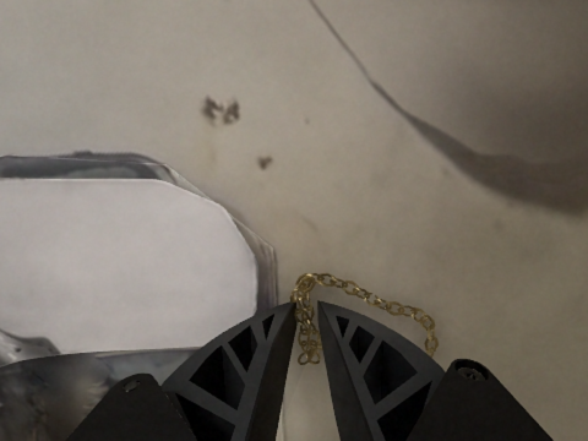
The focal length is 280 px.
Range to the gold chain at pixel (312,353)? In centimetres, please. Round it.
~11 centimetres
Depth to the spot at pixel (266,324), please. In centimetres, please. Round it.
~10 centimetres
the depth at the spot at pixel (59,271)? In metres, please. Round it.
~0.12 metres
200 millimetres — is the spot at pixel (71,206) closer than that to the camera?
yes
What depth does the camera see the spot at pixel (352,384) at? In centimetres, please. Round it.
~6 centimetres
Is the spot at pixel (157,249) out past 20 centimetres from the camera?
no
